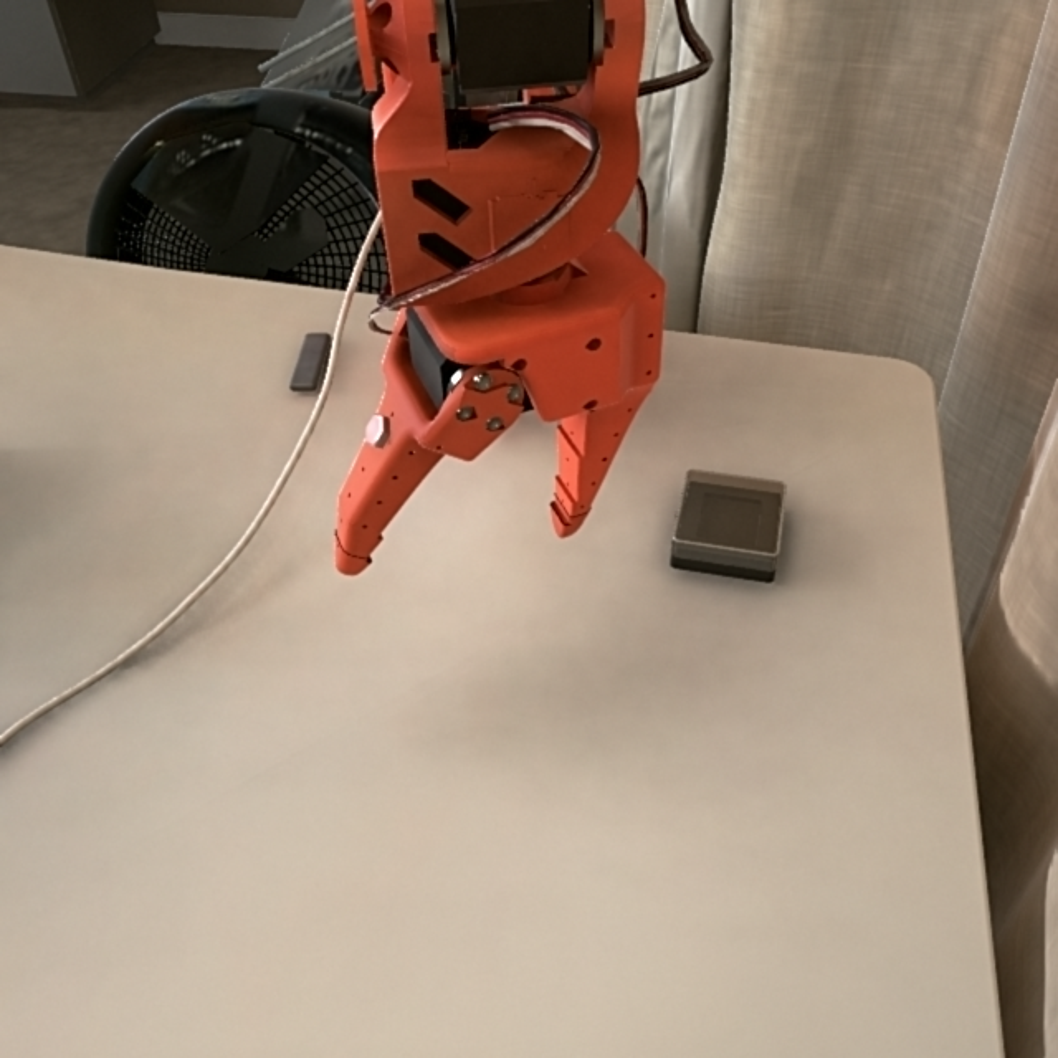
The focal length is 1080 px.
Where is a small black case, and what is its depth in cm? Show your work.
Pixel: (714, 534)
Edges: (674, 518), (781, 532)
Size in pixels = √((781 − 674)² + (532 − 518)²) = 108 px
True size ≈ 4.2 cm
Depth = focal length × true size / size in pixels = 1080 × 4.2 / 108 = 42.0 cm
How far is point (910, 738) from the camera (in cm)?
37.7
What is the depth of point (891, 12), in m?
0.914
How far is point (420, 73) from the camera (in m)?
0.237
